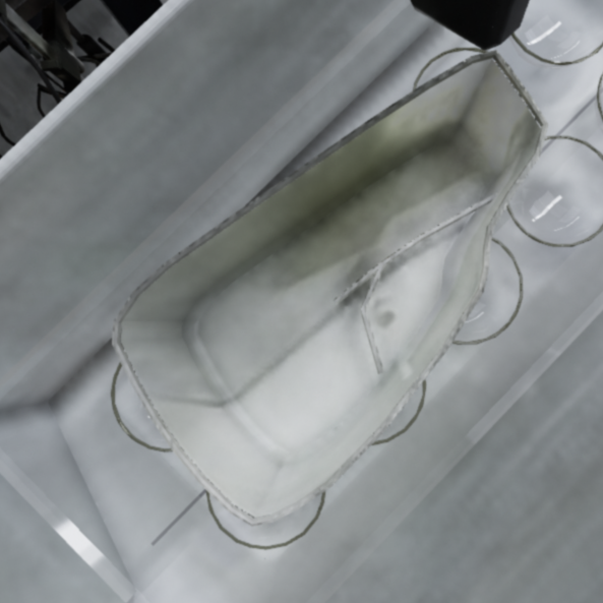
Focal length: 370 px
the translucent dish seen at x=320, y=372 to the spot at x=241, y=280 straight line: 4.4 cm.
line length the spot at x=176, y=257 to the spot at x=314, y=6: 8.1 cm.
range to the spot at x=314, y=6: 10.9 cm.
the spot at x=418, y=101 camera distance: 11.5 cm.
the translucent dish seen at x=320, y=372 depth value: 13.4 cm.
